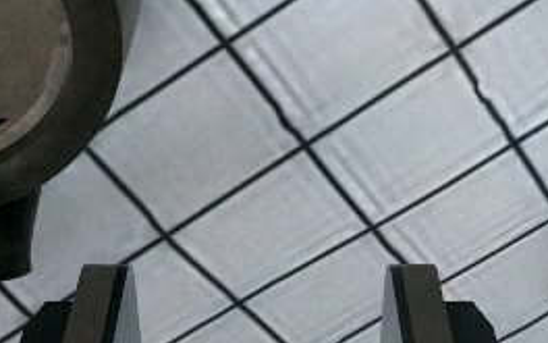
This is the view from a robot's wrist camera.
- distance from camera to the spot at pixel (486, 84) (cm): 28.0
- the spot at pixel (77, 140)/the spot at pixel (428, 217) farther from lens: spot at pixel (428, 217)
- the spot at pixel (409, 123) to the spot at pixel (291, 80) straight line (cm): 3.6
- depth at the spot at pixel (291, 80) (cm): 27.2
- lens-to-spot at pixel (409, 123) distance (cm): 28.3
- foreground pick, the spot at pixel (351, 339) vs the spot at pixel (44, 152): spot at pixel (44, 152)
